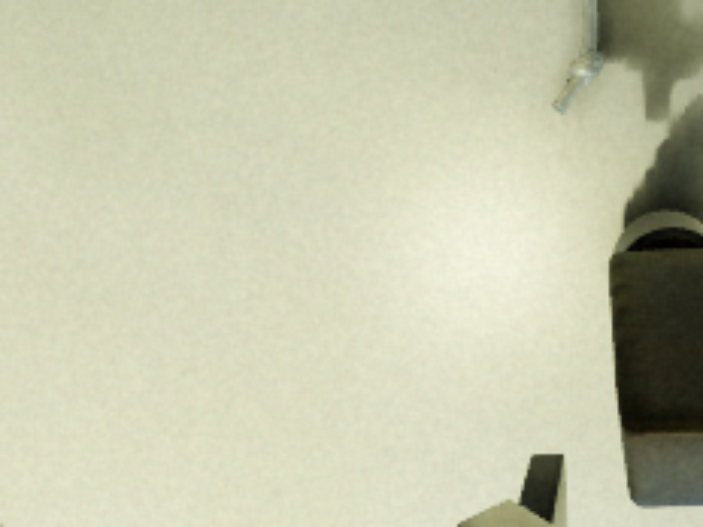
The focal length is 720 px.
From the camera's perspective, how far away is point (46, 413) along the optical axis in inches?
15.87

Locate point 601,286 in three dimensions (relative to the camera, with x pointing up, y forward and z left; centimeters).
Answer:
(-1.0, 29.8, -10.8)

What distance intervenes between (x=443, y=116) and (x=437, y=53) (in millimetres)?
24

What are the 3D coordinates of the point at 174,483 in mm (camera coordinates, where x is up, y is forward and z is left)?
(-109, 399, 78)

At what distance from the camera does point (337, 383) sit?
13.90 inches

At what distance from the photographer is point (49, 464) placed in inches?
16.31

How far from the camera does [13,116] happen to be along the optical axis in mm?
352

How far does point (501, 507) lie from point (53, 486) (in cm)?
35.9

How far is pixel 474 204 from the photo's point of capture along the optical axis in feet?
0.998

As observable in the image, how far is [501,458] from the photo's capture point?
1.122 ft

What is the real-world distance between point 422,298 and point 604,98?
117 mm

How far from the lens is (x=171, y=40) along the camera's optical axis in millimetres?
321

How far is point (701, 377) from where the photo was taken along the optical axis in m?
0.164

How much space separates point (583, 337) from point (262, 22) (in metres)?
0.182
